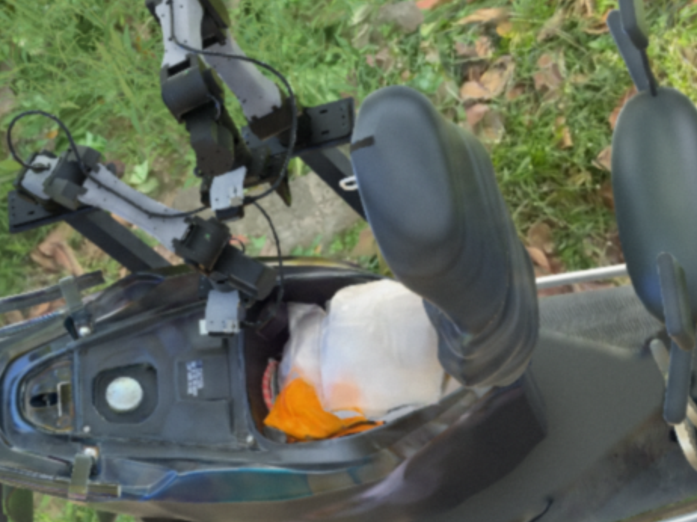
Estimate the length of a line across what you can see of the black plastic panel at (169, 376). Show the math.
Physical span ≈ 28.3 cm
Opposite edges: (73, 380), (239, 374)
Span in pixels = √((239 - 73)² + (380 - 374)²) = 166 px
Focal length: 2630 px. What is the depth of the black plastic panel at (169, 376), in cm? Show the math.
Depth = focal length × physical span / span in pixels = 2630 × 28.3 / 166 = 448.4 cm
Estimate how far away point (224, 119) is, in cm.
399.6
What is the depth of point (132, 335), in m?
4.49
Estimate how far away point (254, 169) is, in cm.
403.7
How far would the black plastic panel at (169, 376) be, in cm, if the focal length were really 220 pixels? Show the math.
Depth = focal length × physical span / span in pixels = 220 × 28.3 / 166 = 37.5 cm
